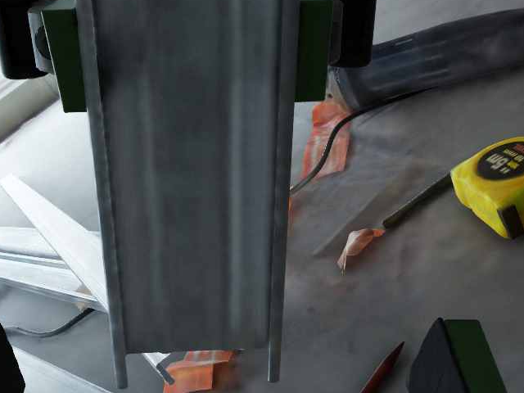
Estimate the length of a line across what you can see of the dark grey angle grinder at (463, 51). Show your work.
Physical size ≈ 6.1 cm
Edge pixels: (455, 20), (471, 77)
Size in pixels = √((471 − 455)² + (77 − 20)²) = 59 px
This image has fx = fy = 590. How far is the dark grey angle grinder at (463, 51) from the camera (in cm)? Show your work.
Depth = focal length × physical size ÷ size in pixels = 590 × 6.1 ÷ 59 = 61.0 cm
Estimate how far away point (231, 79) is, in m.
0.149
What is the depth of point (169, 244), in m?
0.170
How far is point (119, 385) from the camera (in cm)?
17.2
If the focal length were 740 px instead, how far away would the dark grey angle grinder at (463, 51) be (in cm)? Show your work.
Depth = focal length × physical size ÷ size in pixels = 740 × 6.1 ÷ 59 = 76.5 cm
